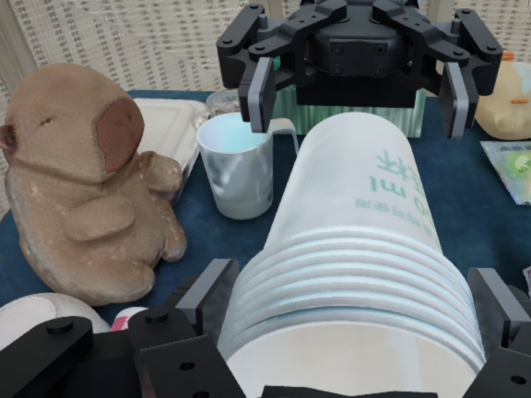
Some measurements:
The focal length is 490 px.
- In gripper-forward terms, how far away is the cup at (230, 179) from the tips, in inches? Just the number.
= 14.1
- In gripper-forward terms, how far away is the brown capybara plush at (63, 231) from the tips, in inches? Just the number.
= 9.1
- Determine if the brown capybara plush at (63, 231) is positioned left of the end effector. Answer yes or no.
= Yes
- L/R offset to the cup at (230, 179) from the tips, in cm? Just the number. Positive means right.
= -13.0
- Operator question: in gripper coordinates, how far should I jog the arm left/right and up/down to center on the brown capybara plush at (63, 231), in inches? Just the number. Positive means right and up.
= [-9.3, -2.1]
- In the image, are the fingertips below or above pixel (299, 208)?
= Below
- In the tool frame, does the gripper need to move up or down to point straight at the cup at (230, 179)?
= down
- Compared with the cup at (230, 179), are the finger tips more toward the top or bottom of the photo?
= Bottom
